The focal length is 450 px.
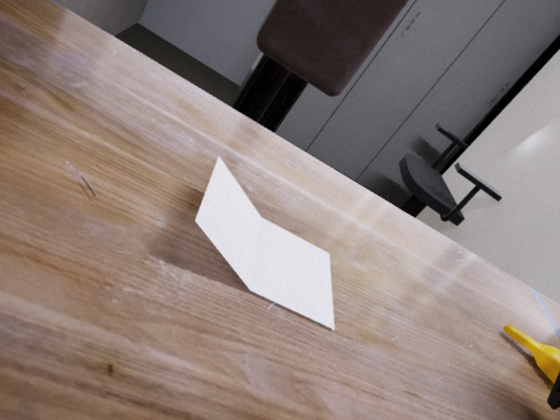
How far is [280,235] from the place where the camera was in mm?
429

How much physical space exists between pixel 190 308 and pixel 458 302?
37.0 cm

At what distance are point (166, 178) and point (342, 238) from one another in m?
0.201

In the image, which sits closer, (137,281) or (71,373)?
(71,373)

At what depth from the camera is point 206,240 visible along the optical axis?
0.370 metres

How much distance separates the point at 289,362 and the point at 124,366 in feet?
0.376

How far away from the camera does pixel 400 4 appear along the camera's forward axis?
67.5 centimetres

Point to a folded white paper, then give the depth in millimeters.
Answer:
[239,241], 368 millimeters

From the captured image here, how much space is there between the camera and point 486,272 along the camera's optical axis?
2.221 ft

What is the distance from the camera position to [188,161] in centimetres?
44.2

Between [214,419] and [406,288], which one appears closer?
[214,419]

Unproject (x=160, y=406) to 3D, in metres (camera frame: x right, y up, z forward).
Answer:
(-0.063, -0.105, 0.249)

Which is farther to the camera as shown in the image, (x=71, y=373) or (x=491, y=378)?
(x=491, y=378)

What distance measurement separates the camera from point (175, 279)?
12.66 inches

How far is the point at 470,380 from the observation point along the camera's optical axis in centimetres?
43.0

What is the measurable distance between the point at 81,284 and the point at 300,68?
1.811 ft

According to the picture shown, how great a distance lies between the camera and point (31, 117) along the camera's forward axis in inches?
14.43

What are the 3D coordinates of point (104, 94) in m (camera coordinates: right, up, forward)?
(-0.167, 0.111, 0.448)
